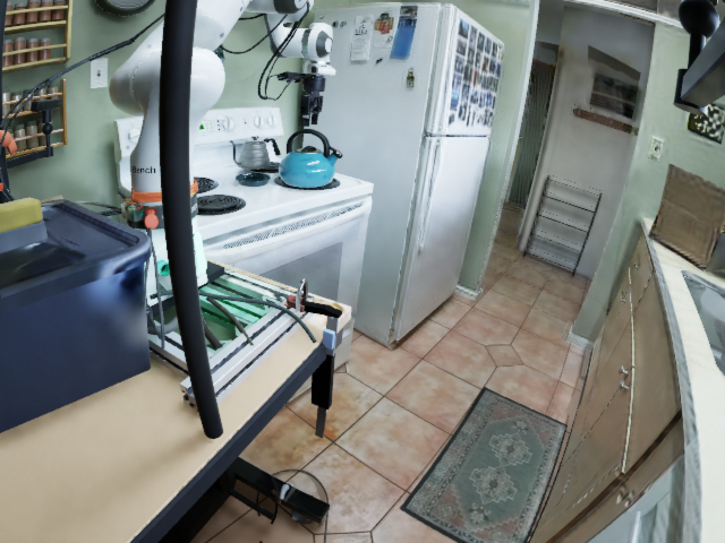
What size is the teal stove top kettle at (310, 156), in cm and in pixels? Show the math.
Physical size ~ 19.7 cm
Endpoints: (298, 186), (321, 132)
Apparent size = sqrt((321 - 298)**2 + (186 - 132)**2) = 59 px
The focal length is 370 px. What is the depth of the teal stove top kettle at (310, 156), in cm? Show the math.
Distance from the camera = focal length * physical size / apparent size = 370 * 19.7 / 59 = 123.5 cm
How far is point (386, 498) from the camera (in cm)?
114.1
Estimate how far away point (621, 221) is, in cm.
170.0
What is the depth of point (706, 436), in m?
0.325
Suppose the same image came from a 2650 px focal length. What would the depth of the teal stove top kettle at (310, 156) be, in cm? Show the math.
Distance from the camera = focal length * physical size / apparent size = 2650 * 19.7 / 59 = 884.8 cm
